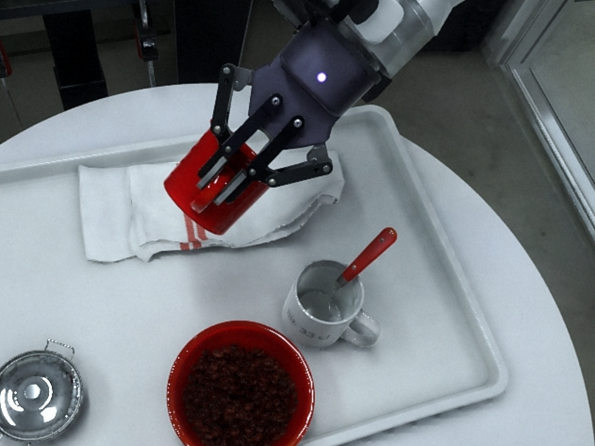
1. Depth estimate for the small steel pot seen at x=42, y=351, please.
The z-distance from the camera to the small steel pot seen at x=42, y=351 is 0.636 metres.
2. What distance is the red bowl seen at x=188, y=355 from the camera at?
The distance from the camera to the red bowl seen at x=188, y=355 is 0.650 metres.
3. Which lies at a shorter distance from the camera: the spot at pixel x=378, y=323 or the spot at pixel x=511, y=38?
Out of the spot at pixel x=378, y=323 and the spot at pixel x=511, y=38, closest to the camera is the spot at pixel x=378, y=323.
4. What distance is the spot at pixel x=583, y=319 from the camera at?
The depth of the spot at pixel x=583, y=319 is 1.689 metres.
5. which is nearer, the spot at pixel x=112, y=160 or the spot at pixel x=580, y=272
Between the spot at pixel x=112, y=160 and the spot at pixel x=580, y=272, the lens is nearest to the spot at pixel x=112, y=160.
